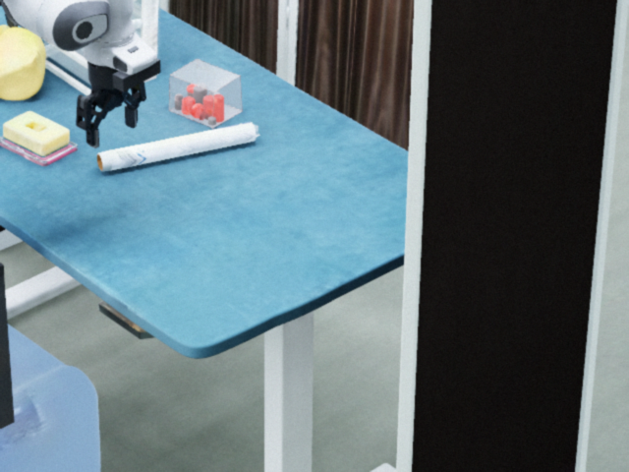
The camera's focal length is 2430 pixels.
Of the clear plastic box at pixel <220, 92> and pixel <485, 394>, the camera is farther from the clear plastic box at pixel <220, 92>.
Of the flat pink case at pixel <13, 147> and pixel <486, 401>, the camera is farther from the flat pink case at pixel <13, 147>.
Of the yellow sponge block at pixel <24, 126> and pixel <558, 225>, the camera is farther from the yellow sponge block at pixel <24, 126>.
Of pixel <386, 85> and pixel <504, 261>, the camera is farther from pixel <386, 85>.
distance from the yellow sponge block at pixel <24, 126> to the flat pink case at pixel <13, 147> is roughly 0.04 m
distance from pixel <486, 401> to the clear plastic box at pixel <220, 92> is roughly 1.05 m
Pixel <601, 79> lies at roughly 3.68 m from the camera.
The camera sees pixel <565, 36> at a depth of 3.54 m.
